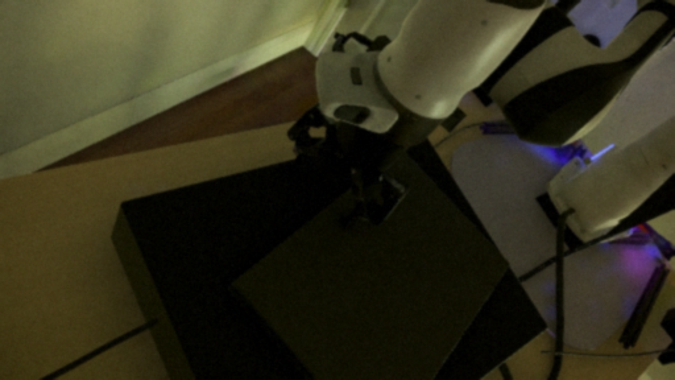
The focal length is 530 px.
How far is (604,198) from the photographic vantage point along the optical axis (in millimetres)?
964

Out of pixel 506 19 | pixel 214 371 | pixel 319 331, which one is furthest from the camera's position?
pixel 319 331

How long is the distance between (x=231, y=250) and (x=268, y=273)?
0.053 metres

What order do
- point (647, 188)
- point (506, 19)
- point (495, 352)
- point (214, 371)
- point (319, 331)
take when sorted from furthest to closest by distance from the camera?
1. point (647, 188)
2. point (495, 352)
3. point (319, 331)
4. point (214, 371)
5. point (506, 19)

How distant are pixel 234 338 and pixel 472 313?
0.307 meters

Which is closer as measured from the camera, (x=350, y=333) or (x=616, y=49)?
(x=616, y=49)

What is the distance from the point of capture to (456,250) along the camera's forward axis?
71.9 centimetres

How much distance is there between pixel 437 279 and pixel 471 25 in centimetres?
36.3

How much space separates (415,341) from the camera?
0.615 meters

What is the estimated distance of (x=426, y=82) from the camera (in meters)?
0.451

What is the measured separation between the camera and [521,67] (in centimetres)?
47.1

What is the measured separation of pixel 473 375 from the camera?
656 millimetres

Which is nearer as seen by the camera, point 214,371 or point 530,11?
point 530,11

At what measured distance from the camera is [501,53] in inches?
16.74

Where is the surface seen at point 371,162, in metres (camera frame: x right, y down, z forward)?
(0.034, -0.028, 0.545)

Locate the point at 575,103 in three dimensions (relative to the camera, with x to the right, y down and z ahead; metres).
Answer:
(0.203, -0.074, 0.453)

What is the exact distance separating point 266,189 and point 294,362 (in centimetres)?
21.1

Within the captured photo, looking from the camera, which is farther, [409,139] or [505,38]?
[409,139]

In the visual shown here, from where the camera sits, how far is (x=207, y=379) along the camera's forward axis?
0.512 meters

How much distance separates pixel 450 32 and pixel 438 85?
0.162 ft

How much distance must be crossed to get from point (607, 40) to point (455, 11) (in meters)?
1.293

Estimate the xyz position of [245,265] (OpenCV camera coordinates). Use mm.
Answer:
(-102, 84, 590)

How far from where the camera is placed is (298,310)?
0.567m
